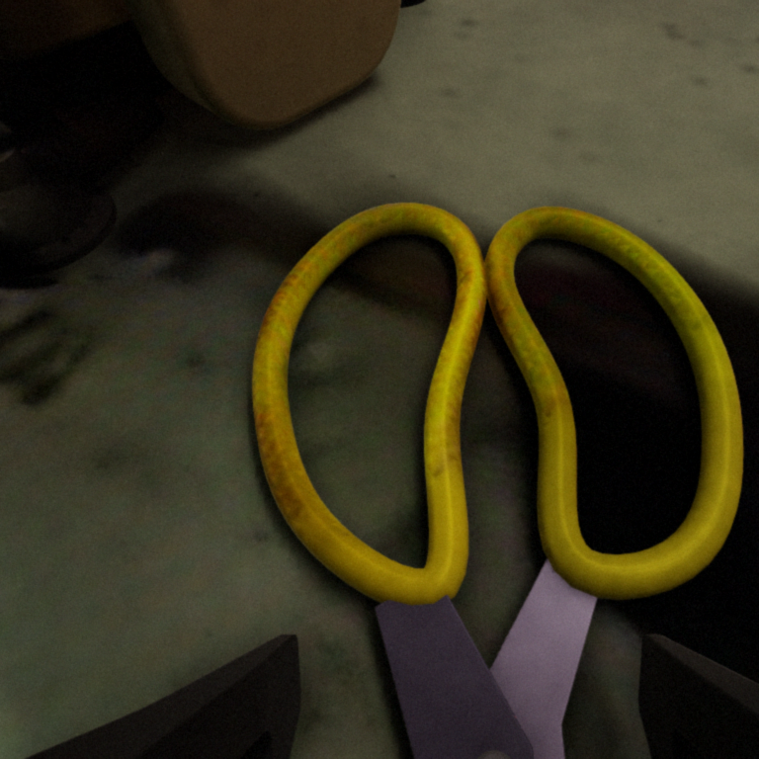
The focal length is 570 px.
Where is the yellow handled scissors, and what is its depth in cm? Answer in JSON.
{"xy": [477, 718], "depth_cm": 9.8}
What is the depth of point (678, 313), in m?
0.150
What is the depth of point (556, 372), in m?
0.137
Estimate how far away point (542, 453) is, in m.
0.127
